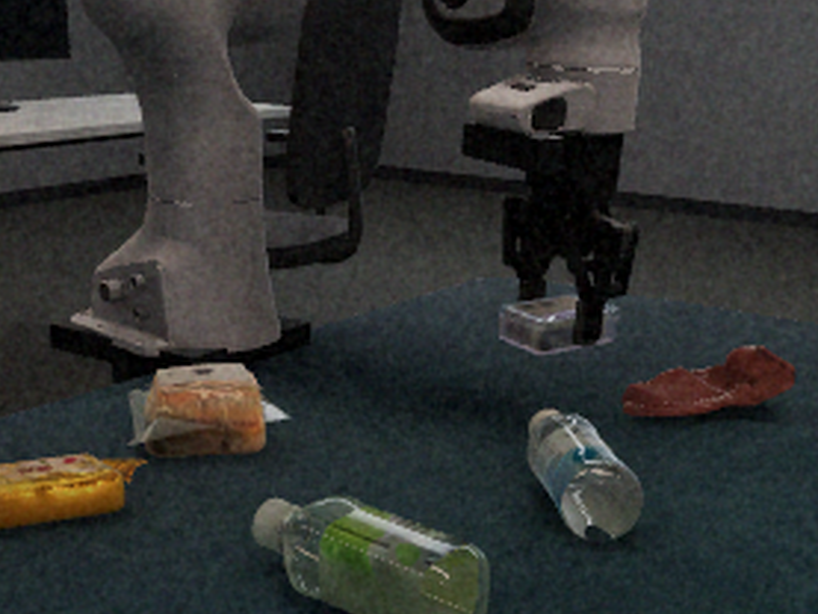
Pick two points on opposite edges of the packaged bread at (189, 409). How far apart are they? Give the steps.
Actual span ≈ 11.5 cm
Edges: (133, 412), (273, 406)
Span in the image = √((273 − 133)² + (412 − 406)²) = 140 px
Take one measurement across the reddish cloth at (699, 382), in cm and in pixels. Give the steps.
Actual span ≈ 14.8 cm
Edges: (623, 396), (793, 367)
Span in the image = √((793 − 623)² + (396 − 367)²) = 172 px
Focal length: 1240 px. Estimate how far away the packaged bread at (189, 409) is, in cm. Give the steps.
Distance from the camera = focal length × actual span / span in the image = 1240 × 11.5 / 140 = 101.9 cm
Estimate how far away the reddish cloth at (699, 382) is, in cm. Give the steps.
Distance from the camera = focal length × actual span / span in the image = 1240 × 14.8 / 172 = 106.7 cm
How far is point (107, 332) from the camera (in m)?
1.219
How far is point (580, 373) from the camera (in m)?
1.202
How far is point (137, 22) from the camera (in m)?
1.045
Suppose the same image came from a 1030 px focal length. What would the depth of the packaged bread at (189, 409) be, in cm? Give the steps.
Distance from the camera = focal length × actual span / span in the image = 1030 × 11.5 / 140 = 84.6 cm
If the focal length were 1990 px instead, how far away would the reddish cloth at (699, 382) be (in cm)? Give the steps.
Distance from the camera = focal length × actual span / span in the image = 1990 × 14.8 / 172 = 171.2 cm
